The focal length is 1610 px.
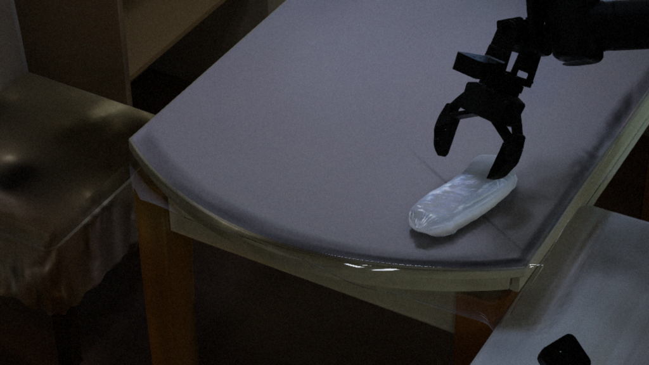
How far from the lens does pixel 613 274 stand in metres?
2.539

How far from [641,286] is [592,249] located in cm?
11.2

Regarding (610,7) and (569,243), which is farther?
(569,243)

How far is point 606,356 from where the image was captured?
2.388m

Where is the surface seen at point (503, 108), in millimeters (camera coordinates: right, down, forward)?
(271, -113, 2440)

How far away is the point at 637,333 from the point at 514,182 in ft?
1.017

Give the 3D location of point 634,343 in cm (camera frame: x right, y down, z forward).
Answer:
(46.3, 24.0, 240.9)

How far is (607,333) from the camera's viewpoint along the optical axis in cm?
242.8

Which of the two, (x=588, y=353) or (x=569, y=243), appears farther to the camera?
(x=569, y=243)

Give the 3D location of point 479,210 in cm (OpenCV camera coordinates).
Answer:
(24.0, 4.4, 250.1)

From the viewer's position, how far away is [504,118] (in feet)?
8.048

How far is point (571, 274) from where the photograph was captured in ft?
8.341

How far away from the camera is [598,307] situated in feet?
8.124

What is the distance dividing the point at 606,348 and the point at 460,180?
0.348 metres

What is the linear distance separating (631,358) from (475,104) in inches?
17.65

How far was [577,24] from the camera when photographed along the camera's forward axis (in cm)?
238.2

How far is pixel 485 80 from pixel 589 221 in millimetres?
340

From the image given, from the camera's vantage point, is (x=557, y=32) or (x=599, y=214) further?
(x=599, y=214)

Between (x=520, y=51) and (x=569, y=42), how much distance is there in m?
0.110

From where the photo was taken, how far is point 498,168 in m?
2.453

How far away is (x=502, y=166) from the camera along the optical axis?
2.449 metres
